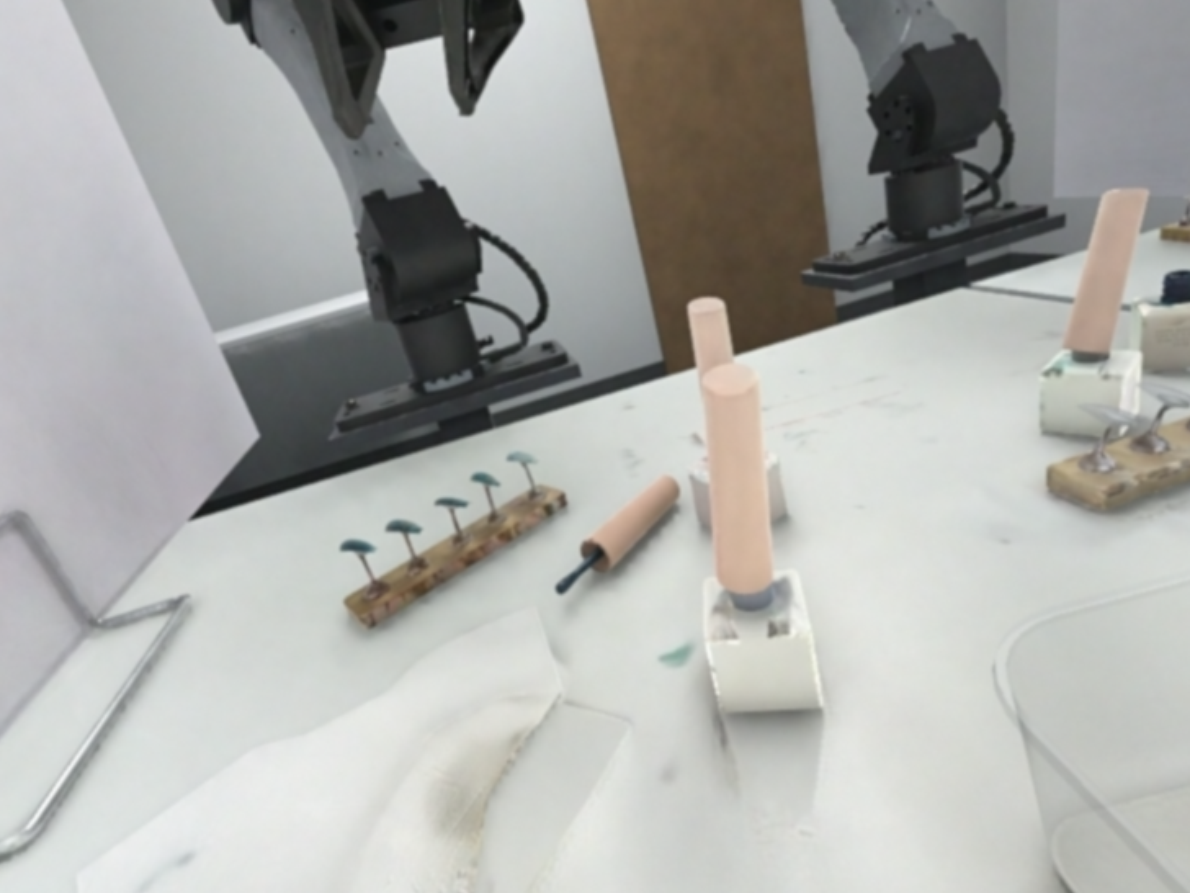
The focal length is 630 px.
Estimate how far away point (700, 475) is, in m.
0.260
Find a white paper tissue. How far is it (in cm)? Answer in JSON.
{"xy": [376, 859], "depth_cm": 16.0}
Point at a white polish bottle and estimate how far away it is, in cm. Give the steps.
Position in the image: (759, 648)
Edge pixels: (755, 592), (767, 709)
Size in the image = √((767 - 755)² + (709 - 592)²) = 118 px
True size ≈ 3.4 cm
Depth = focal length × true size / size in the image = 630 × 3.4 / 118 = 18.2 cm
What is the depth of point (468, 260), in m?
0.490
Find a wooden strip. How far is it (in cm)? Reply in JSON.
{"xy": [525, 506], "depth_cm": 31.8}
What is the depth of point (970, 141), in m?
0.556
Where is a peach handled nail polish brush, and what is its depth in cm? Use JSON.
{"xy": [630, 529], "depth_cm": 26.4}
